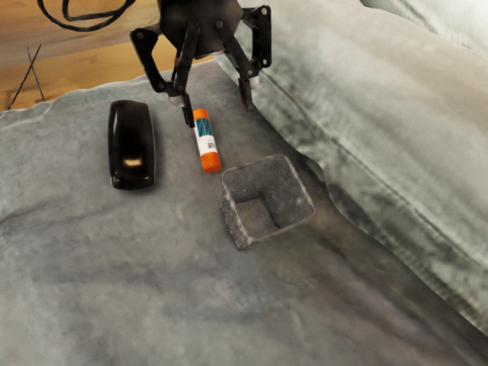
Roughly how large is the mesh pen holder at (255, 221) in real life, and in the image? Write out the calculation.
True size ≈ 9.8 cm
Edge pixels: (248, 162), (279, 234)
Apparent size = sqrt((279 - 248)^2 + (234 - 162)^2) = 78 px
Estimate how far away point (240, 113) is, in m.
0.554
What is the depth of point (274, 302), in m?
0.382
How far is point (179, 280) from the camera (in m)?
0.394
